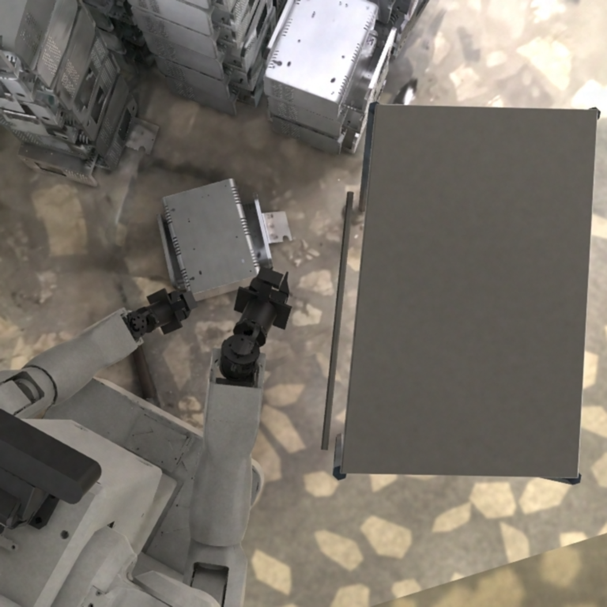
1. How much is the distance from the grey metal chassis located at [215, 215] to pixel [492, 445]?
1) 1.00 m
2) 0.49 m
1
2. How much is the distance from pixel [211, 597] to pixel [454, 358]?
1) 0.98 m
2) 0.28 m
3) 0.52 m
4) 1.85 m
3
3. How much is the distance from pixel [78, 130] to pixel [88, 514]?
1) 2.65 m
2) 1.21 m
2
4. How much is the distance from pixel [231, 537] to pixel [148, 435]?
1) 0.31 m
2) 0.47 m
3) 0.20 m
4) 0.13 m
2
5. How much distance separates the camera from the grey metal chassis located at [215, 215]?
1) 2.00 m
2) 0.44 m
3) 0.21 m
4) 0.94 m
1
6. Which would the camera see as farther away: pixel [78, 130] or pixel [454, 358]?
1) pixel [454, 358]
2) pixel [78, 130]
2
